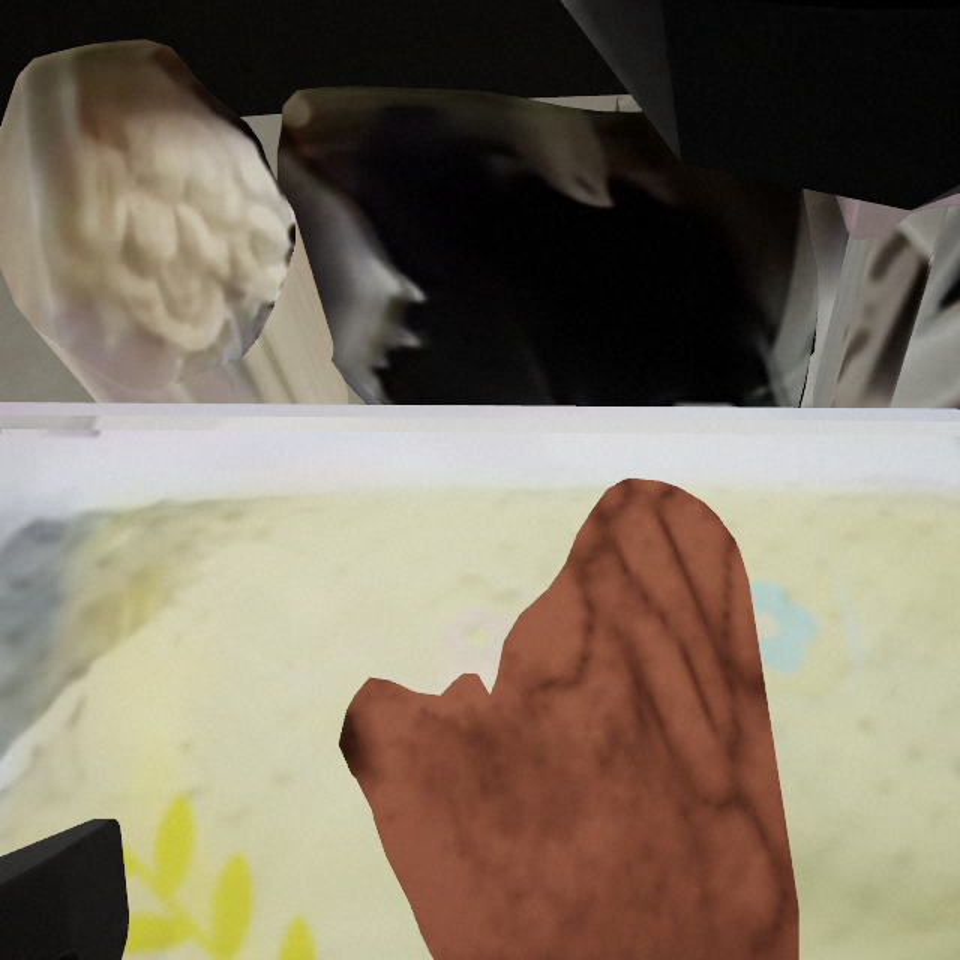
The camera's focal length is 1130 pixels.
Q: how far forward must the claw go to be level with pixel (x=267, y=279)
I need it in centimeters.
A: 41.3 cm
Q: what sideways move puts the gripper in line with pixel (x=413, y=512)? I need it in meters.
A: 0.021 m to the left
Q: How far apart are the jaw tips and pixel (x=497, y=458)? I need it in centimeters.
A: 12.8 cm
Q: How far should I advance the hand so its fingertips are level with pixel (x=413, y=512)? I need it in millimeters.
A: 109 mm
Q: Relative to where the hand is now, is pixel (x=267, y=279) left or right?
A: Left
